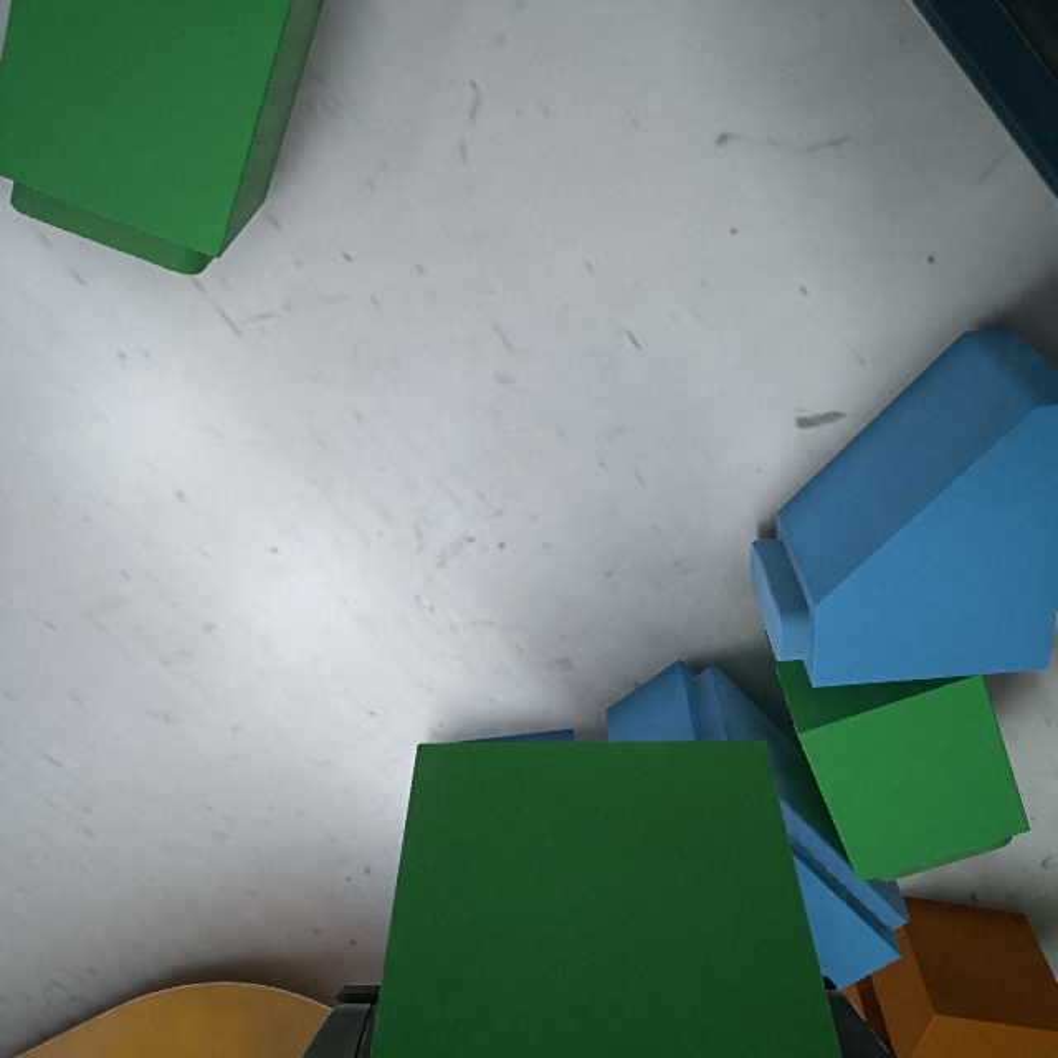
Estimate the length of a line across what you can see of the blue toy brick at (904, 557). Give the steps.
Physical size ≈ 4.9 cm
Endpoints: (904, 390), (904, 680)
Apparent size = 680 - 390 = 290 px
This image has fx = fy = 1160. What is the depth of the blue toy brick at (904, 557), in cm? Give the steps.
Depth = focal length · physical size / apparent size = 1160 · 4.9 / 290 = 19.6 cm
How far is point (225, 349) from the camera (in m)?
0.20
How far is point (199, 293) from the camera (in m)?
0.19
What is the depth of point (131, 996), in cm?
27.5
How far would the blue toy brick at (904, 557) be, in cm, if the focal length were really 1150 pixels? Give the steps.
Depth = focal length · physical size / apparent size = 1150 · 4.9 / 290 = 19.4 cm
